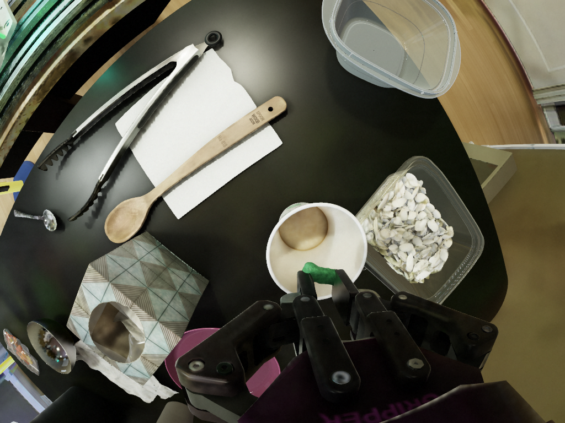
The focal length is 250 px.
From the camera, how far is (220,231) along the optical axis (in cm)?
31.9

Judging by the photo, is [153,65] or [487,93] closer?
[153,65]

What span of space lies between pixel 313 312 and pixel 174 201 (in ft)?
0.849

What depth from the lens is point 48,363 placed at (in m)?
0.288

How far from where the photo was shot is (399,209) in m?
0.294

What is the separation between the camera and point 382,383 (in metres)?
0.064

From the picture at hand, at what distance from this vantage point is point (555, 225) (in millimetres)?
398

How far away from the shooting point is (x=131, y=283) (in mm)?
207

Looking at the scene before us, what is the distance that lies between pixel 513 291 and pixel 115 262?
0.743 meters

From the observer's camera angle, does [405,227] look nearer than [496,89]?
Yes

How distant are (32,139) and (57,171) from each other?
15.2 cm

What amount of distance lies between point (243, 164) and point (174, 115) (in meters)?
0.113

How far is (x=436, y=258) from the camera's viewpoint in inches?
11.89

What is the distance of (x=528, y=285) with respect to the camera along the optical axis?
371 mm

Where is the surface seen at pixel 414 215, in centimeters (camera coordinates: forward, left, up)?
(29.7, -17.0, -0.5)

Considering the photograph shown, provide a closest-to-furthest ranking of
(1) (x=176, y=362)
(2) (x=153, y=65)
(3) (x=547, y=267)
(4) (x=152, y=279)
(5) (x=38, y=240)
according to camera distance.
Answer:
1. (1) (x=176, y=362)
2. (4) (x=152, y=279)
3. (2) (x=153, y=65)
4. (5) (x=38, y=240)
5. (3) (x=547, y=267)

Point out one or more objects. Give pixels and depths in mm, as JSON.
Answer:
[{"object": "green cylinder", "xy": [322, 275], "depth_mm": 157}, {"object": "patterned tissue box", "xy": [144, 286], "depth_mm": 218}, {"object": "brown wooden spoon", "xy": [123, 223], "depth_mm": 303}, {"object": "small bowl", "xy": [49, 343], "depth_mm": 316}]

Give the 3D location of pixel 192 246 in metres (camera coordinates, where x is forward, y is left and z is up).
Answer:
(0.321, 0.120, -0.046)
